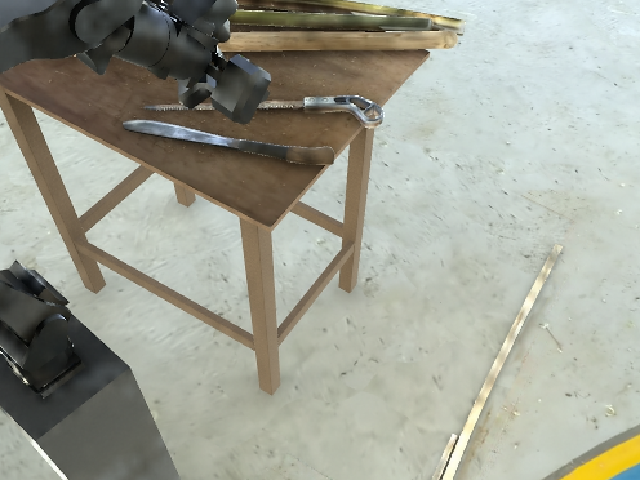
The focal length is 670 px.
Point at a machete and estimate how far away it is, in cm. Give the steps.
Position in the image: (172, 133)
Opposite edges: (124, 126), (333, 157)
Size in pixels = √((333 − 124)² + (157 − 126)²) = 211 px
Real size ≈ 35.5 cm
Distance = focal length × real size / size in pixels = 670 × 35.5 / 211 = 112.7 cm
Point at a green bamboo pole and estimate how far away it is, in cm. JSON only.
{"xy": [407, 21], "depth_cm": 131.1}
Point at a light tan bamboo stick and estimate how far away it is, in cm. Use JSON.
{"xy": [250, 40], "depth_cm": 122.6}
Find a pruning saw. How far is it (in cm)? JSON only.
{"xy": [352, 101], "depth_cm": 119.7}
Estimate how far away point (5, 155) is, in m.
2.074
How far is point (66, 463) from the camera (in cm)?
89.3
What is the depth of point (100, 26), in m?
0.575
